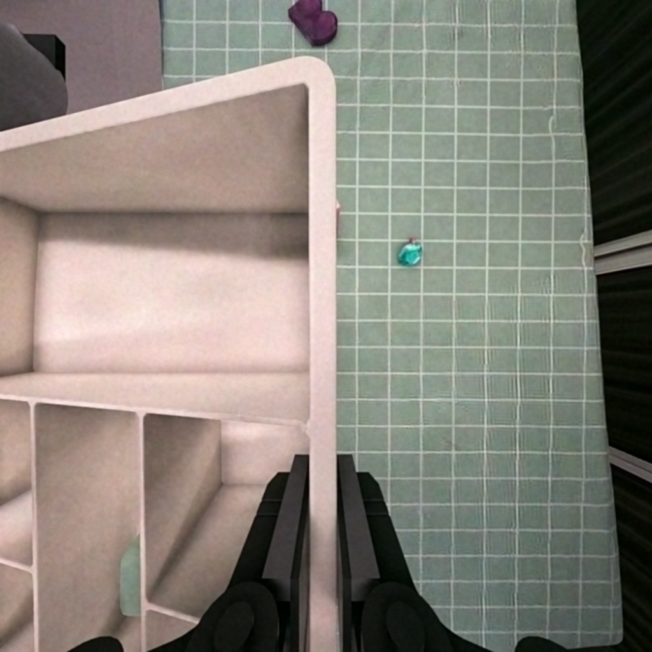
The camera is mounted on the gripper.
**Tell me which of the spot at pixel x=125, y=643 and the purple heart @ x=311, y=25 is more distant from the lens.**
the purple heart @ x=311, y=25

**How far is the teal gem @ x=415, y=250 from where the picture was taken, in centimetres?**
27.6 cm

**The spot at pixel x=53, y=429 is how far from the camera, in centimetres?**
7.3 cm

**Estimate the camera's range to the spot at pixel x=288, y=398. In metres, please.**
0.066 m

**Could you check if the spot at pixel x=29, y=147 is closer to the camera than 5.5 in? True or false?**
true

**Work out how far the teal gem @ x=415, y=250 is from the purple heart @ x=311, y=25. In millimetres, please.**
350 mm

